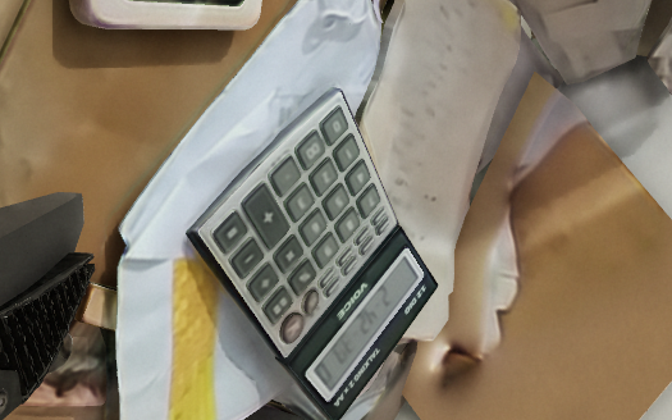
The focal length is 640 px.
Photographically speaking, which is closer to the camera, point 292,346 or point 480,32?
point 292,346

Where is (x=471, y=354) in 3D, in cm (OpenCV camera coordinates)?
(10.9, 11.6, 52.8)

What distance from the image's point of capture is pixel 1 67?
0.774 ft

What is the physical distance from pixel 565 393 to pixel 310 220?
0.821ft

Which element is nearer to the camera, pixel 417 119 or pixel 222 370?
pixel 222 370

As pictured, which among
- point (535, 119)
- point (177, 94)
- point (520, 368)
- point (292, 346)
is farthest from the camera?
point (535, 119)

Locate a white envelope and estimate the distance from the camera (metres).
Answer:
[213,380], 0.382 metres

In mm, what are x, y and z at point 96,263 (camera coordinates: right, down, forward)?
(-113, 25, 300)

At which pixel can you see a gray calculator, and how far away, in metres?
(311, 233), 0.386 metres

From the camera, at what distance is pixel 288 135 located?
0.361m

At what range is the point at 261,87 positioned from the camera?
348mm

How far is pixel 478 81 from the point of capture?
52.4 centimetres

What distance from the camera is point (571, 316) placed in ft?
1.670

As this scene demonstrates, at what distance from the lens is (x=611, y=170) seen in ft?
1.790

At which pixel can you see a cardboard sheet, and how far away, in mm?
(566,318), 510 mm

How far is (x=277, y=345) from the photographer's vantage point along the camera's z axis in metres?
0.388

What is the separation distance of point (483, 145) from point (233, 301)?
0.974 ft

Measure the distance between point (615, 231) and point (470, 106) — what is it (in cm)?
15.2

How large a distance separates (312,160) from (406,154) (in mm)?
115

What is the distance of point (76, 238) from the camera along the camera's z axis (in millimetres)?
177
